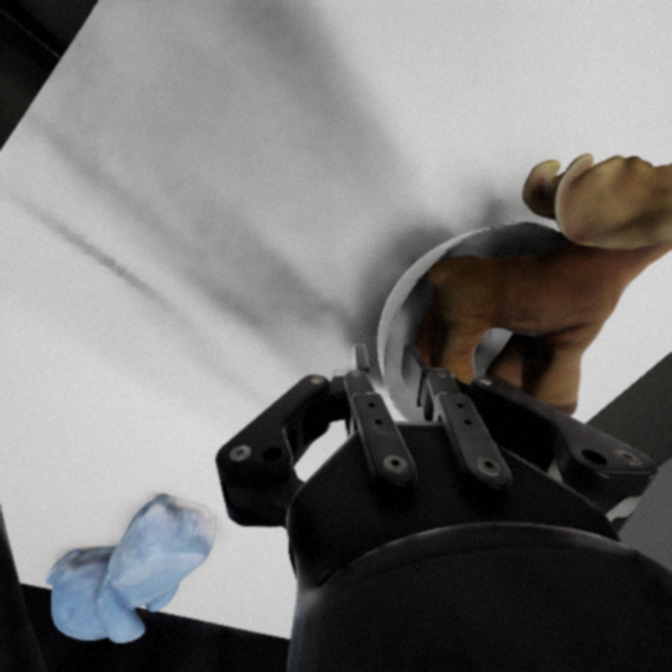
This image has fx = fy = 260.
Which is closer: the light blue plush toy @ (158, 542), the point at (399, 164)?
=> The point at (399, 164)
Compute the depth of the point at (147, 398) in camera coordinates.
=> 223 millimeters
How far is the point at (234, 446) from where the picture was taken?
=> 85 millimeters
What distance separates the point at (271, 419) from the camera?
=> 97 millimeters
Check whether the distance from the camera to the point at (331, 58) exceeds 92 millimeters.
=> Yes
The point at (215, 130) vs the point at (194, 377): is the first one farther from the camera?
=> No
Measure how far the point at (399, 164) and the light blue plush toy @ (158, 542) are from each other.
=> 373 millimeters
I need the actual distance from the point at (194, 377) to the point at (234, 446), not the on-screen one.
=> 166 millimeters
